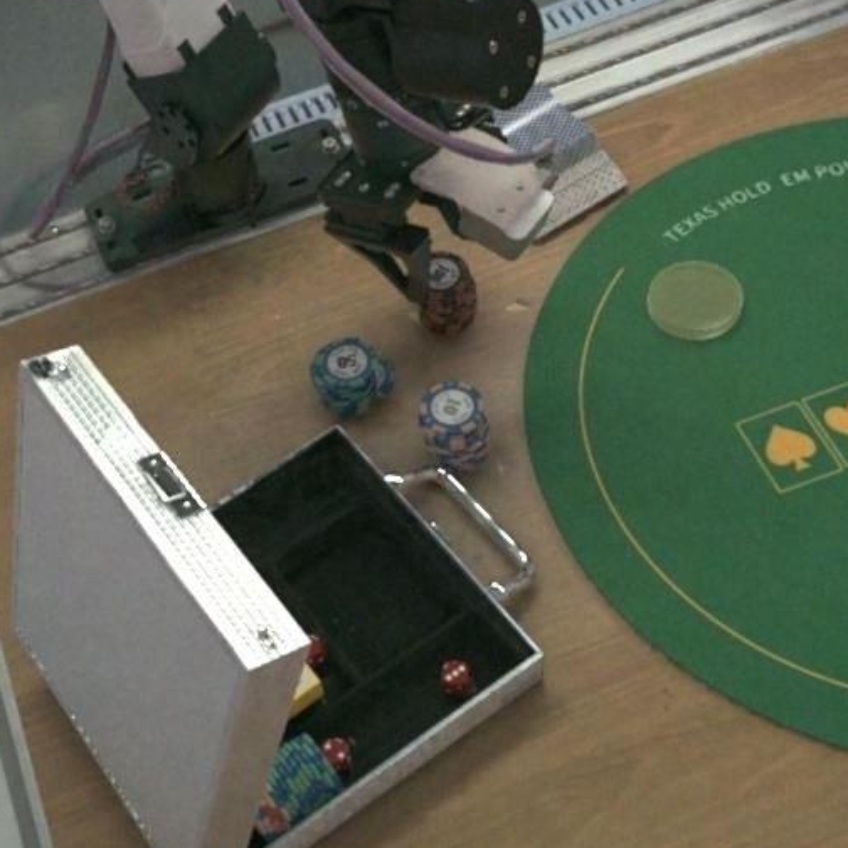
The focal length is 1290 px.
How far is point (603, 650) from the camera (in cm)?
74.5
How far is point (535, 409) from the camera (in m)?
0.831
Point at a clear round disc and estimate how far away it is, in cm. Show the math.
Location: (697, 315)
Endpoints: (647, 300), (743, 300)
Apparent size = 743 - 647 = 96 px
Actual size ≈ 6.1 cm
Distance from the camera = focal length · actual size / apparent size = 1290 · 6.1 / 96 = 82.0 cm
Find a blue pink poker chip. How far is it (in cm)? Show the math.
Location: (466, 406)
Endpoints: (421, 408), (484, 408)
Apparent size = 484 - 421 = 63 px
Actual size ≈ 3.9 cm
Distance from the camera = focal length · actual size / apparent size = 1290 · 3.9 / 63 = 79.9 cm
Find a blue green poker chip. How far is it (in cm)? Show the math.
Location: (349, 372)
Endpoints: (316, 363), (378, 363)
Apparent size = 378 - 316 = 62 px
Actual size ≈ 4.0 cm
Distance from the camera = focal length · actual size / apparent size = 1290 · 4.0 / 62 = 83.2 cm
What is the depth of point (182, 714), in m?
0.581
